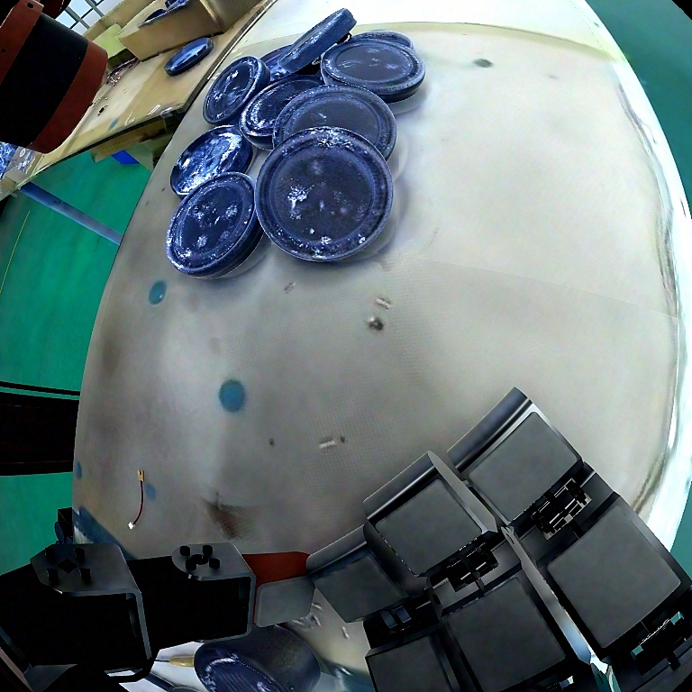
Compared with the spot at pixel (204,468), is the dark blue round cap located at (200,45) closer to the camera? No.
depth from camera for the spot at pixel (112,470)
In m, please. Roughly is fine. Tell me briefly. Close to 0.18 m.
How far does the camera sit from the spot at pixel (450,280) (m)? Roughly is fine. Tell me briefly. 0.14 m from the camera.
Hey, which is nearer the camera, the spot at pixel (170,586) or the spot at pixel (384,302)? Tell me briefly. Going with the spot at pixel (170,586).
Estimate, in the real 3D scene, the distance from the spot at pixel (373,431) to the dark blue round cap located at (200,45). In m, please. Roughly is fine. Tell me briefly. Just about 0.46 m.
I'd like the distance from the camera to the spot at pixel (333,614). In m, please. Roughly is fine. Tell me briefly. Somewhere near 0.13 m.
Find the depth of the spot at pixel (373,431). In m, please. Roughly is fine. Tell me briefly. Depth: 0.14 m.
